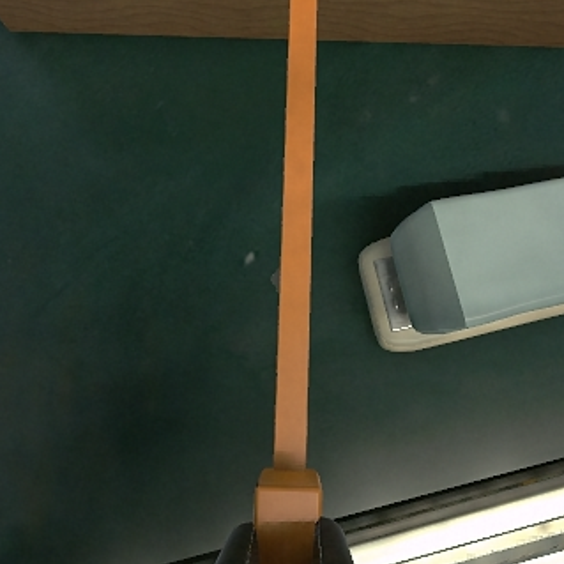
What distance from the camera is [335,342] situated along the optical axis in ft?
0.651

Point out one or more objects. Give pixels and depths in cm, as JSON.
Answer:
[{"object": "orange stick", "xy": [278, 534], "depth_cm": 9.5}, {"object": "grey stapler", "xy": [469, 285], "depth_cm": 13.9}]

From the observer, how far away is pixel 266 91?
0.217 meters

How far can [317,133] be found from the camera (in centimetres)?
21.4

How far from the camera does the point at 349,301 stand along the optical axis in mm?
201

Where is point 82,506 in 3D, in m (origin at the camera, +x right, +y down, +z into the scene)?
(-0.068, 0.076, 0.191)

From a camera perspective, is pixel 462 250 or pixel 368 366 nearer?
pixel 462 250

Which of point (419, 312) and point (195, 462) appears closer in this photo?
point (419, 312)

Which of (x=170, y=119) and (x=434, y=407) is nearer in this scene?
(x=434, y=407)

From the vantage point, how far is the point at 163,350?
0.654ft

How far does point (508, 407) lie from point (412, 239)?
3.26 inches

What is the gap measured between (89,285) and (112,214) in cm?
2.8

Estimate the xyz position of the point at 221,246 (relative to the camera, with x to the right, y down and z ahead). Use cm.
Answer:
(-2.3, -1.4, 20.6)

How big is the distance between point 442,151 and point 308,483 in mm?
154

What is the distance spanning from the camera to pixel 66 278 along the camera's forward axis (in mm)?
205

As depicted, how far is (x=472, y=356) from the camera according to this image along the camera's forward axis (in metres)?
0.196

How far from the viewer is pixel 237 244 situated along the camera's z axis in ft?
0.676

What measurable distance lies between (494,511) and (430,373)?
5.1cm
